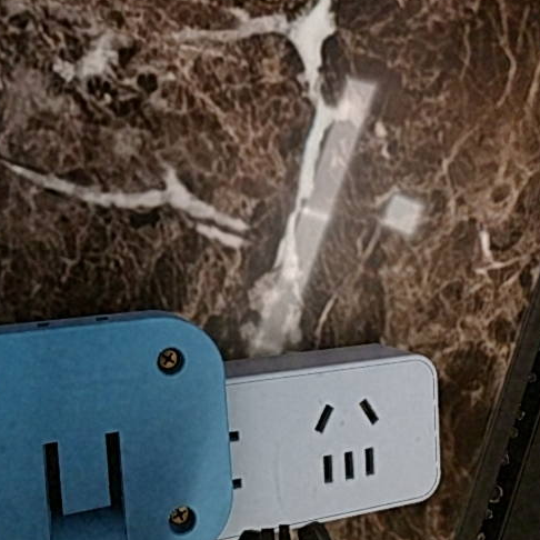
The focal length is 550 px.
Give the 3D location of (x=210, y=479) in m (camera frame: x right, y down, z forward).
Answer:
(-0.014, 0.048, 0.127)

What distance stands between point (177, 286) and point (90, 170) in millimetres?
42

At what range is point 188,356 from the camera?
4.89 inches

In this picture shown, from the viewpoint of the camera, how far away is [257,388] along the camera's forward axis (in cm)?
14.7

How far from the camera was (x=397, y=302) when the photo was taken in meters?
0.190

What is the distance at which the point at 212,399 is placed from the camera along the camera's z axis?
0.414 feet

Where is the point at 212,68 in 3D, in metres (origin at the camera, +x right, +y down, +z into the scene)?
(-0.017, -0.061, 0.166)

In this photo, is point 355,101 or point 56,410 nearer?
point 56,410

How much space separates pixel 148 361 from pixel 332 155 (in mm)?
95

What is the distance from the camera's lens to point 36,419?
0.373 ft

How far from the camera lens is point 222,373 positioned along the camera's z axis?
0.417 ft

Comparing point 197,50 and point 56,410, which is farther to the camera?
point 197,50

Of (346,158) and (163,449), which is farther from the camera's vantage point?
(346,158)

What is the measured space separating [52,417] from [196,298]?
0.062 m

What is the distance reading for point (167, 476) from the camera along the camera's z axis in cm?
12.3

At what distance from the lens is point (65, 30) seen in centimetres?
15.3

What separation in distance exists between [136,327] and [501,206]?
143mm

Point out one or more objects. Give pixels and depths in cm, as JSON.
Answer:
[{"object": "blue square plug", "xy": [81, 473], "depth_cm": 11.7}]
